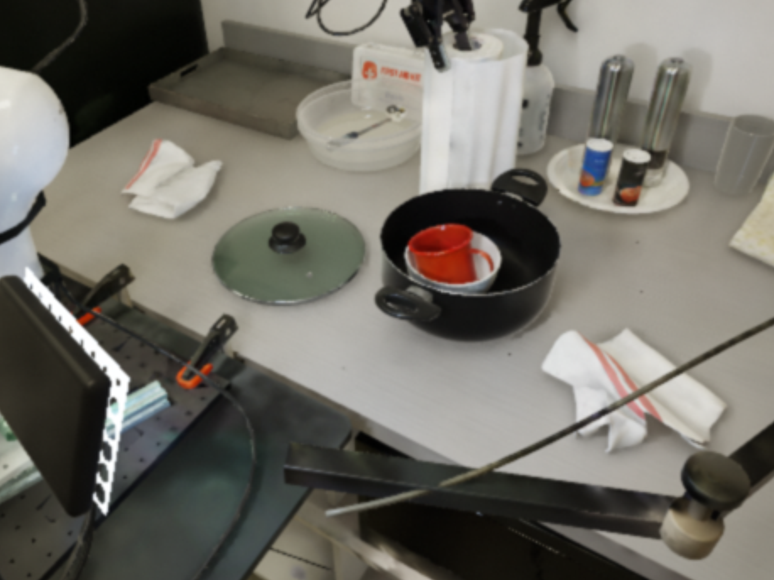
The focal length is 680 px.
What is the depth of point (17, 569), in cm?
65.8
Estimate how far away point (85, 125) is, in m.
1.531
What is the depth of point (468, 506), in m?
0.439
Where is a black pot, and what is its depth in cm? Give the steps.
Pixel: (511, 311)
Opposite edges: (382, 285), (561, 240)
Size in pixels = sqrt((561 - 382)**2 + (285 - 240)**2) = 185 px
Real size ~ 25.5 cm
Depth = focal length * real size / size in pixels = 680 * 25.5 / 185 = 93.7 cm
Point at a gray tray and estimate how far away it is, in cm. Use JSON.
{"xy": [217, 83], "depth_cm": 162.3}
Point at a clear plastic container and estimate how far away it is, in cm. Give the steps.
Pixel: (404, 147)
Opposite edges: (309, 146), (415, 152)
Size in pixels = sqrt((415 - 309)**2 + (152 - 146)**2) = 106 px
Real size ~ 20.2 cm
Depth = focal length * real size / size in pixels = 680 * 20.2 / 106 = 129.6 cm
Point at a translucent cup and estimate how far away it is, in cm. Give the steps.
Pixel: (751, 158)
Opposite edges: (735, 195), (759, 115)
Size in pixels = sqrt((759 - 735)**2 + (195 - 115)**2) = 84 px
Real size ~ 13.4 cm
Depth = focal length * real size / size in pixels = 680 * 13.4 / 84 = 108.5 cm
